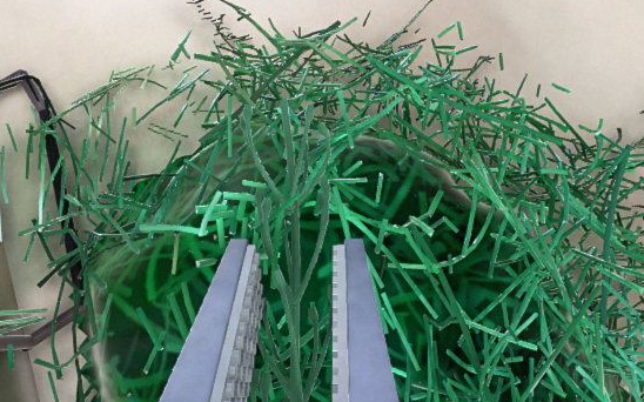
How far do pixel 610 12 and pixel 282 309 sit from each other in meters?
0.287

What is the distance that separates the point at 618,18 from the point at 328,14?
0.620 feet

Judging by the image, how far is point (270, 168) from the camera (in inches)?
9.64

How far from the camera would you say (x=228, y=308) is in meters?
0.117

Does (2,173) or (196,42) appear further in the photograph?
(196,42)

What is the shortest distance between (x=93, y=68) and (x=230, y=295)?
0.261 m

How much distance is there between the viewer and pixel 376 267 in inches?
8.64

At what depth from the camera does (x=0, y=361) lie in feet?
0.851

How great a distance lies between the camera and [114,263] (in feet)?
0.822

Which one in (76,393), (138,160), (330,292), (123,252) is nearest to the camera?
(330,292)

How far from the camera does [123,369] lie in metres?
0.221

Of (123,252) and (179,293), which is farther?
(123,252)

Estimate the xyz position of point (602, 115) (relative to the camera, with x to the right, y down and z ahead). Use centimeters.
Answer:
(17.2, -5.2, 31.1)

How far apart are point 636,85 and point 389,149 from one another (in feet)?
0.586

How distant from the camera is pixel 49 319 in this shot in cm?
29.0

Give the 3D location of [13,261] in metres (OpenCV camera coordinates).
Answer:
(-0.173, 0.034, 0.298)

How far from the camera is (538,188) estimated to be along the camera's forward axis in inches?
11.86
